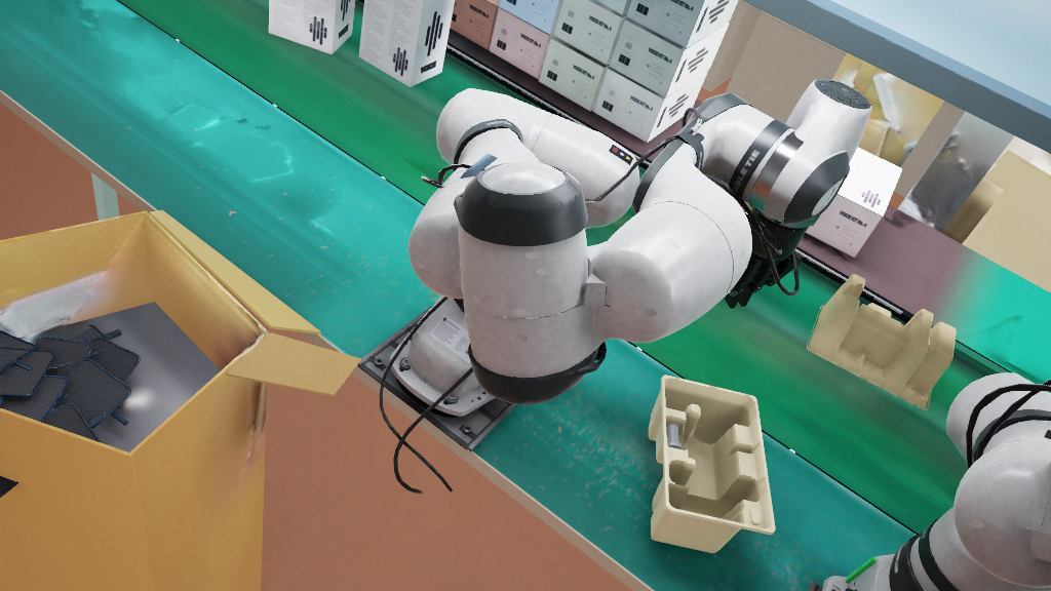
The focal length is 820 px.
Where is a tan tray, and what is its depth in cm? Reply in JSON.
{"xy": [728, 443], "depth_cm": 113.4}
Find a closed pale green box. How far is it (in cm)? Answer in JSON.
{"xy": [579, 70], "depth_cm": 177.7}
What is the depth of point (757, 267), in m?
1.119
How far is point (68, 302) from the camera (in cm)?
126.3
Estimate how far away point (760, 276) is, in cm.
114.7
